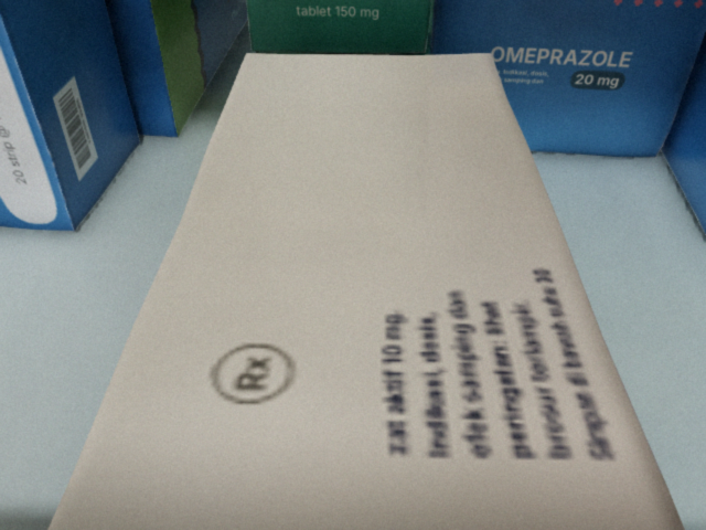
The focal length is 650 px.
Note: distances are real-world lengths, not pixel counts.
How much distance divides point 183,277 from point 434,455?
55mm

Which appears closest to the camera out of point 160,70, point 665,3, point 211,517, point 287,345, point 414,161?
point 211,517

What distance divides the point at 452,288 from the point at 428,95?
8.2 centimetres

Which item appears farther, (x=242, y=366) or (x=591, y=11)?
(x=591, y=11)

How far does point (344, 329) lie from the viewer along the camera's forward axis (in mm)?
105

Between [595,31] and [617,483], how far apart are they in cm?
20.0

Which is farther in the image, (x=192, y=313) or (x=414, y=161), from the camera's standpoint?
(x=414, y=161)

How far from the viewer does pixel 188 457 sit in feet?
0.28

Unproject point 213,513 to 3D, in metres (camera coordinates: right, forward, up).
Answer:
(-0.017, 0.079, -0.030)

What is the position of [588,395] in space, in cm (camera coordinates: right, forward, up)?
(3.4, 9.4, -1.9)

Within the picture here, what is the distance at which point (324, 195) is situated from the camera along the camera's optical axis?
13.7 centimetres

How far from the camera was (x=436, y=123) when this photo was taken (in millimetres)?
164

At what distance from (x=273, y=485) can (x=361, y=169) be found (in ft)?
0.27

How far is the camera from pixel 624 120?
25.9cm

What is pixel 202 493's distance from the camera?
0.267 ft

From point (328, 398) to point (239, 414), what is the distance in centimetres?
1.3

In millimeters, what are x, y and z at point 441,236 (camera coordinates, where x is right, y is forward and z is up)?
(17, 124, 5)

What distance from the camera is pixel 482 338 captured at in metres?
0.10

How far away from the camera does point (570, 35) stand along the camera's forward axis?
0.786 feet

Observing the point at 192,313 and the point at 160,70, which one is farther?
the point at 160,70

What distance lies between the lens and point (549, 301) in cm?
11.0

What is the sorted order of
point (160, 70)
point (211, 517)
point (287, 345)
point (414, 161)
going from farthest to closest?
point (160, 70)
point (414, 161)
point (287, 345)
point (211, 517)

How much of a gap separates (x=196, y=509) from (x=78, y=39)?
194mm
